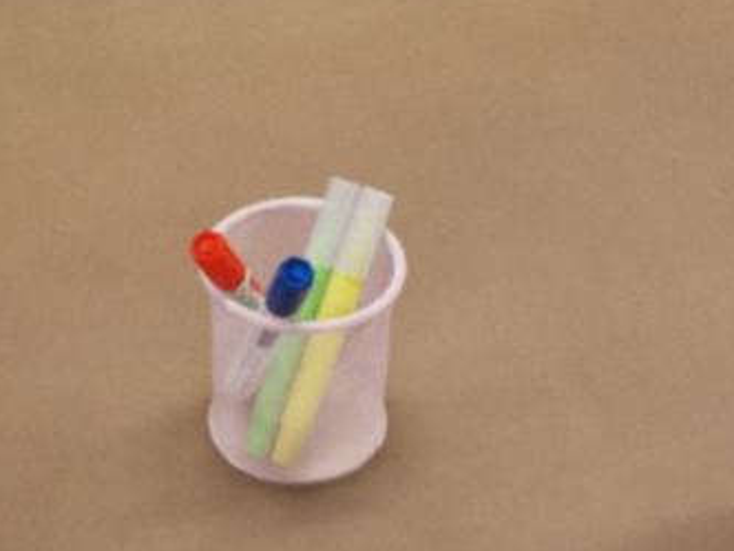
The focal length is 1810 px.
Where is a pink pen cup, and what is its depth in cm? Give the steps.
Location: (290, 388)
Endpoints: (212, 364), (386, 354)
Size in the image = √((386 - 212)² + (364 - 354)²) = 174 px
Actual size ≈ 7.7 cm
Depth = focal length · actual size / size in the image = 1810 · 7.7 / 174 = 80.1 cm
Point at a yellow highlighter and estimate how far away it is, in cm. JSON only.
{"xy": [359, 260], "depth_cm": 79.8}
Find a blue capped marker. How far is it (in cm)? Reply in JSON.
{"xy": [284, 302], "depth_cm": 73.5}
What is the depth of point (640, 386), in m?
0.883
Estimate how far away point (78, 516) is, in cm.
78.1
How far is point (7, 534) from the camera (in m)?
0.769
